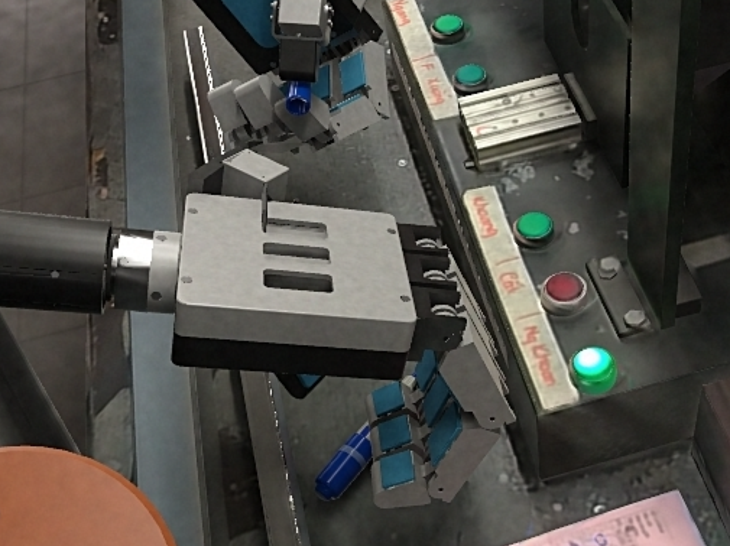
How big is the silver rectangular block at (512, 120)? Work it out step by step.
True size: about 8.1 cm
Endpoints: (466, 132), (573, 105)
Size in pixels = sqrt((573 - 466)^2 + (132 - 105)^2) = 110 px
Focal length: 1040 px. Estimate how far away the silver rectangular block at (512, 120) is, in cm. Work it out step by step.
Distance from the camera = focal length * true size / size in pixels = 1040 * 8.1 / 110 = 76.6 cm
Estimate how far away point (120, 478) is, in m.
0.27
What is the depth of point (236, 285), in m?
0.49
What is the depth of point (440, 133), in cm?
79.2
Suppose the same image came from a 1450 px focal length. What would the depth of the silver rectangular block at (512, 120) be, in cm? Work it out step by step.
Distance from the camera = focal length * true size / size in pixels = 1450 * 8.1 / 110 = 106.8 cm
